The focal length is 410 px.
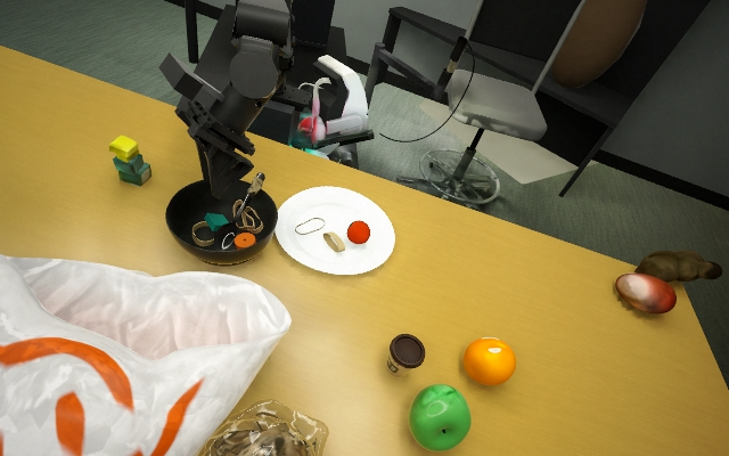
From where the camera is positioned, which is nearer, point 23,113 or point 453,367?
point 453,367

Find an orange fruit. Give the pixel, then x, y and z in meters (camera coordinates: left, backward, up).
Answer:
(488,355), at (-0.181, -0.595, -0.186)

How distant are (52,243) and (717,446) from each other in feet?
3.556

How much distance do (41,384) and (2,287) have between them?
5.25 inches

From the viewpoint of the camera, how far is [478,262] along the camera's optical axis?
0.810 metres

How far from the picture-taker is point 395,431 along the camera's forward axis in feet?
1.786

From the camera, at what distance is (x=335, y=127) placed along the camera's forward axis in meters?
1.151

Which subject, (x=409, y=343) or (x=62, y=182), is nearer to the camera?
(x=409, y=343)

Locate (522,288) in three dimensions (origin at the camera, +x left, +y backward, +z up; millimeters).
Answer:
(-306, -787, -118)

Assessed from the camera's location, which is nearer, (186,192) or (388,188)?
(186,192)

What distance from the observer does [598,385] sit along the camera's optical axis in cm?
67.1

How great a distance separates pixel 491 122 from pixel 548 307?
1.165 m

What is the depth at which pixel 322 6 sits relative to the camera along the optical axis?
1.526 metres

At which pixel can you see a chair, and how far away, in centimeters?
[519, 119], 176.9 centimeters

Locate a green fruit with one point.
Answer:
[431, 414]

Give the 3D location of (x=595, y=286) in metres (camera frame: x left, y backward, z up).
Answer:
(-0.478, -0.841, -0.121)

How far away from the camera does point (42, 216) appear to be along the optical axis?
650 millimetres

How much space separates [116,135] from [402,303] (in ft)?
2.177

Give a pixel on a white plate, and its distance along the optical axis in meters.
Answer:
[369, 254], 0.747 meters

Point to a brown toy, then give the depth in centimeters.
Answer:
[660,261], 86.3 centimeters

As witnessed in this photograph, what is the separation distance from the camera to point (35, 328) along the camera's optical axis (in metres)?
0.395

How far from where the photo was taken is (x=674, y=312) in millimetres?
842
